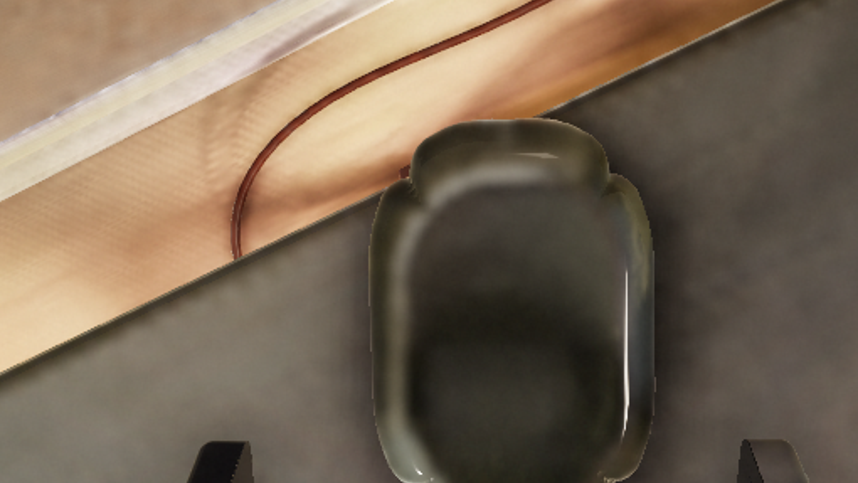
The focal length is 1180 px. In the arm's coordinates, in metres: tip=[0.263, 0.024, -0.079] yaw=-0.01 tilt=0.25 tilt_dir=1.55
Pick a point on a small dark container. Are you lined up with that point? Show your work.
Small dark container: at (519, 379)
Where the gripper would land: (495, 442)
Offset right in the picture ≈ 0.003 m
Offset up in the picture ≈ 0.010 m
Picture right, in the arm's axes = (cos(yaw), sin(yaw)) = (cos(-0.01), sin(-0.01)) = (1.000, -0.010)
Picture up, in the arm's axes = (-sin(yaw), cos(yaw)) = (0.010, 1.000)
Move = offset right × picture right + offset up × picture up = 0.003 × (1.000, -0.010) + 0.010 × (0.010, 1.000) = (0.003, 0.010) m
Goal = tip + move = (0.263, 0.024) + (0.003, 0.010) = (0.266, 0.034) m
Length of the move = √(0.003² + 0.010²) = 0.010 m
Lined up (within 0.02 m)? 0.010 < 0.02, so yes
